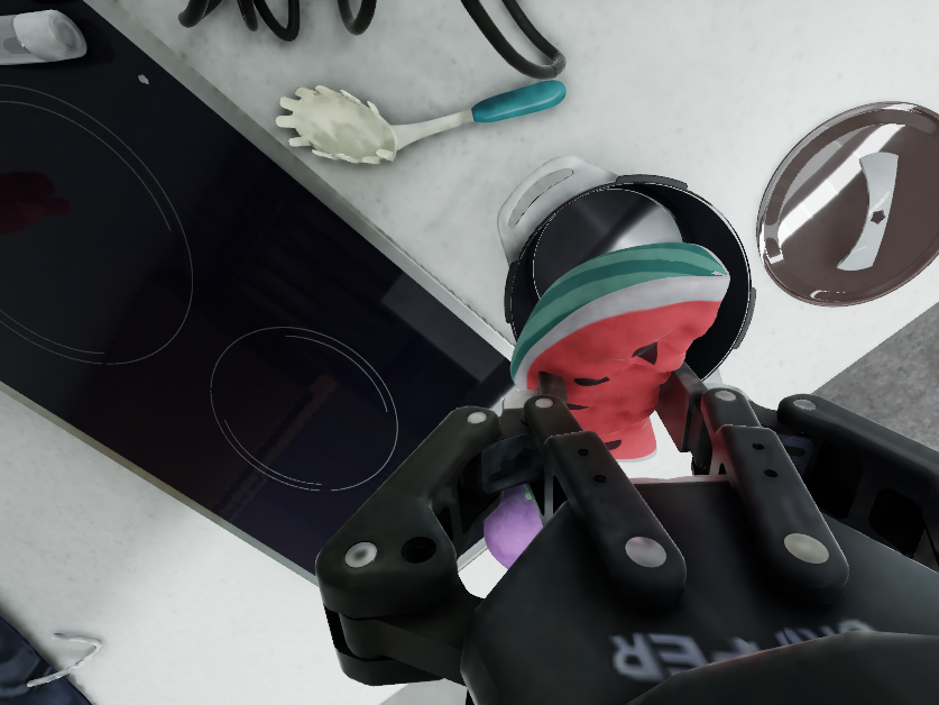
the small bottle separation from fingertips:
34.4 centimetres
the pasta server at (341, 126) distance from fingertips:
21.3 centimetres
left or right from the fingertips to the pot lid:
right
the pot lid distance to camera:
25.1 centimetres
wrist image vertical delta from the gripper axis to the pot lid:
up: 5.0 centimetres
